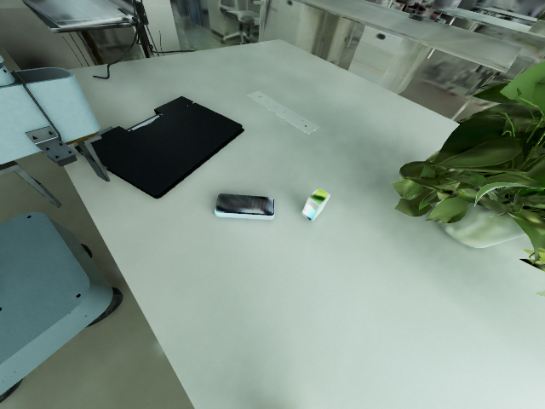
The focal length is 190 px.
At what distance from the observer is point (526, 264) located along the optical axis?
0.415 m

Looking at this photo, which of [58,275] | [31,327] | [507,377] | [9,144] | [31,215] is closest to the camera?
[9,144]

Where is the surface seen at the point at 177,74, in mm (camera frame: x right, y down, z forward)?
(-370, -507, 740)

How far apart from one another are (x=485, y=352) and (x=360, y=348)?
0.211m

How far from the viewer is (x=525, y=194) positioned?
1.011 ft

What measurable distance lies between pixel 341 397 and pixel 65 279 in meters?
0.881

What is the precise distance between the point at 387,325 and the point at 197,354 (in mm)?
296

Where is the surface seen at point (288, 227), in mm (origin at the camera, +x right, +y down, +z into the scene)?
(33, 49, 396)

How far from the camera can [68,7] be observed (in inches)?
24.89

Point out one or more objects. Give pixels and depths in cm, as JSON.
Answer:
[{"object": "green potted plant", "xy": [508, 164], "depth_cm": 32.5}, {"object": "small white box", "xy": [312, 212], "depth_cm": 39.0}, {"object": "white power strip", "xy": [298, 120], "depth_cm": 64.3}, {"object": "black folder", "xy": [177, 130], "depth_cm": 51.5}]

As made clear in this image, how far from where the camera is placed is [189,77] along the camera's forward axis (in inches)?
28.93

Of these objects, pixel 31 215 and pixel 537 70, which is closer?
pixel 537 70

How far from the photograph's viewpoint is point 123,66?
72.3cm

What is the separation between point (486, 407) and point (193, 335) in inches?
16.69

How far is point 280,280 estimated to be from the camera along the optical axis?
332 mm

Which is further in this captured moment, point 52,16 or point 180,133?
point 52,16

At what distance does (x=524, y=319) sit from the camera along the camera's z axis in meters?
0.343

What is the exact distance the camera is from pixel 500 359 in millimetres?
302
